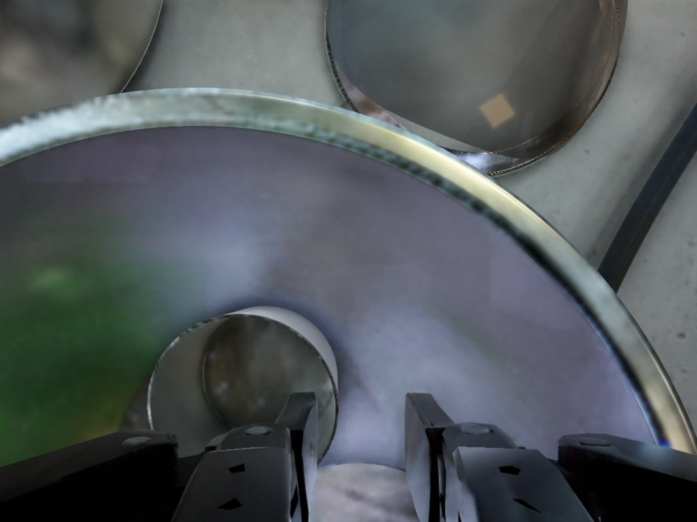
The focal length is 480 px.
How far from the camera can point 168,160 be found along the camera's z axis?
0.11 m

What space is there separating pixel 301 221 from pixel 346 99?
59 millimetres

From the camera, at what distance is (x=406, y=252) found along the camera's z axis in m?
0.13

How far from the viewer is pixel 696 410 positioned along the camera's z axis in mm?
167

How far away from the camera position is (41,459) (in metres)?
0.07

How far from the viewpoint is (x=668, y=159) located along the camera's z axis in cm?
15.8

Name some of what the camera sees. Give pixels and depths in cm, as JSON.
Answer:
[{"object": "dark cord", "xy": [613, 268], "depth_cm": 15.3}]

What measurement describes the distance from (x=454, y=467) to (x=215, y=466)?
0.03 meters

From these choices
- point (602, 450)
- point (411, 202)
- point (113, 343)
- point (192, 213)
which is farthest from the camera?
point (113, 343)

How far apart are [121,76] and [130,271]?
0.07 metres

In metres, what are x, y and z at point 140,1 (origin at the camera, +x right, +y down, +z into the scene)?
(-0.065, -0.082, 0.150)

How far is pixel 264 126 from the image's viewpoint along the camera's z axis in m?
0.09

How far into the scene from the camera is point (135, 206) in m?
0.12

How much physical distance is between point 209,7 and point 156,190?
3.61 inches

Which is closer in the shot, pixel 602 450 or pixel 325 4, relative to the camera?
pixel 602 450

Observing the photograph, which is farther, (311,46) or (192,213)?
(311,46)

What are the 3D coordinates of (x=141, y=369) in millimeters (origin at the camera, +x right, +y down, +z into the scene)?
(-70, 37, 162)

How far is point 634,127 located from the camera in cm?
17.2
